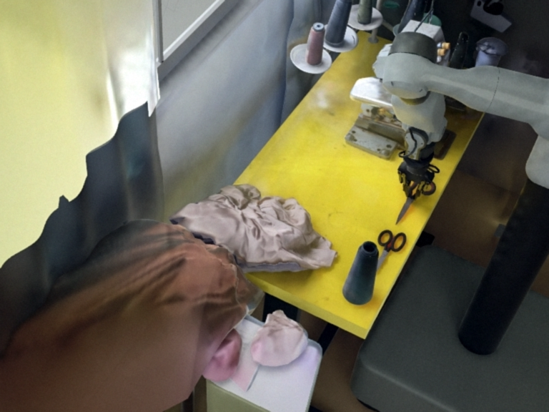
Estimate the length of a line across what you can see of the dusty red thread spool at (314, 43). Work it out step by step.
Actual size ≈ 12.9 cm
Edge pixels: (312, 65), (318, 22)
Size in pixels = sqrt((318 - 312)^2 + (65 - 22)^2) = 43 px
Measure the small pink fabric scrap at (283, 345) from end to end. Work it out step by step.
Actual size ≈ 10.7 cm
Edge pixels: (258, 329), (298, 355)
Size in pixels = sqrt((298 - 258)^2 + (355 - 329)^2) = 48 px
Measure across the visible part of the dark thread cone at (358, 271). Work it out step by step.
Actual size ≈ 6.1 cm
Edge pixels: (350, 268), (375, 278)
Size in pixels = sqrt((375 - 350)^2 + (278 - 268)^2) = 27 px
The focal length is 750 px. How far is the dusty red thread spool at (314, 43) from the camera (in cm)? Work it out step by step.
Distance from the camera = focal length * actual size / size in pixels = 750 * 12.9 / 43 = 225.0 cm
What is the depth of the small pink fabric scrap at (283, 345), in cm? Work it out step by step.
Distance from the camera = focal length * actual size / size in pixels = 750 * 10.7 / 48 = 167.2 cm
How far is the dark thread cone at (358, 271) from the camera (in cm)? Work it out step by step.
Distance from the camera = focal length * actual size / size in pixels = 750 * 6.1 / 27 = 169.4 cm
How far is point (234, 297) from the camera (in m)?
1.680
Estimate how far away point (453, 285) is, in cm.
246.9
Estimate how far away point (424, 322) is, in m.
2.361
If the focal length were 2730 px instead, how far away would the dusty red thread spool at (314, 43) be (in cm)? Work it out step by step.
Distance from the camera = focal length * actual size / size in pixels = 2730 * 12.9 / 43 = 819.0 cm
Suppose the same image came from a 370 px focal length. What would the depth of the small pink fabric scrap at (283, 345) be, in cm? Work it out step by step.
Distance from the camera = focal length * actual size / size in pixels = 370 * 10.7 / 48 = 82.5 cm
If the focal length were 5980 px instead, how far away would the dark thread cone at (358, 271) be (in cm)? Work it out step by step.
Distance from the camera = focal length * actual size / size in pixels = 5980 * 6.1 / 27 = 1351.0 cm
